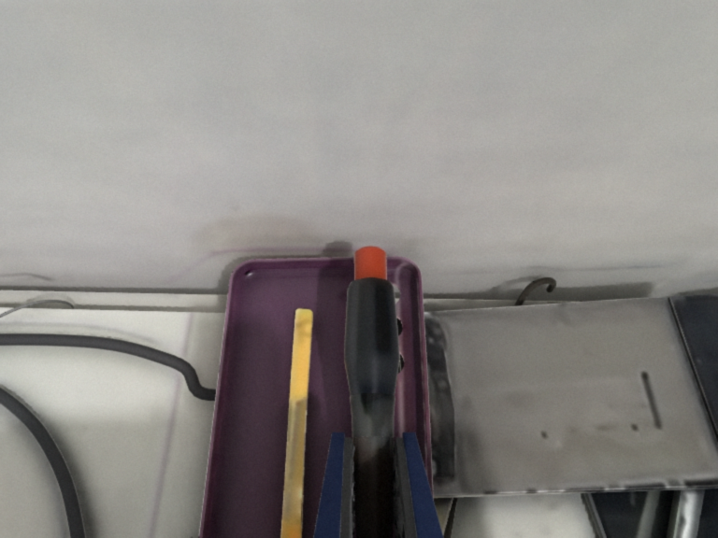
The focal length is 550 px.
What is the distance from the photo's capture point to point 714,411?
192 mm

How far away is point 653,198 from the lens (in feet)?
0.61

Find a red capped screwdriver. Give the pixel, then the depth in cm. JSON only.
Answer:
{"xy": [364, 320], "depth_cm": 16.6}

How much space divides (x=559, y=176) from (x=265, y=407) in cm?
12.7

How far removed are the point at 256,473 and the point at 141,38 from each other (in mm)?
135

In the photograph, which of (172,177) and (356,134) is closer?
(356,134)

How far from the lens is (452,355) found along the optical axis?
0.691 feet

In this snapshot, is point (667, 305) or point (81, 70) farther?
point (667, 305)

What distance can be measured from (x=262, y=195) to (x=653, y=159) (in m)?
0.13

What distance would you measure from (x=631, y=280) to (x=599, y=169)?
98 millimetres

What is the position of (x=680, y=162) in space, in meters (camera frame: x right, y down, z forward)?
(0.099, -0.033, 0.169)

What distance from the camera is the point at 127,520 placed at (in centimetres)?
19.3

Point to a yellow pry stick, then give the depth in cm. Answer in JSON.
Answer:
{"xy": [297, 435], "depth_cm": 18.5}

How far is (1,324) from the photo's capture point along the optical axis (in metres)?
0.22

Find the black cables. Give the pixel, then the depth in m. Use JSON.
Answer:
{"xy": [121, 344], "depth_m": 0.216}

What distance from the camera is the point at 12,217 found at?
0.20 metres

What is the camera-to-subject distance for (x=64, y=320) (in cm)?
22.4

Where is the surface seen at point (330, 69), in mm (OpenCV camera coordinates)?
(-7, -50, 136)

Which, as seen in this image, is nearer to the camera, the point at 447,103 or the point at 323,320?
the point at 447,103

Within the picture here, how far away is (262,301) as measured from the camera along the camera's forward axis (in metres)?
0.21
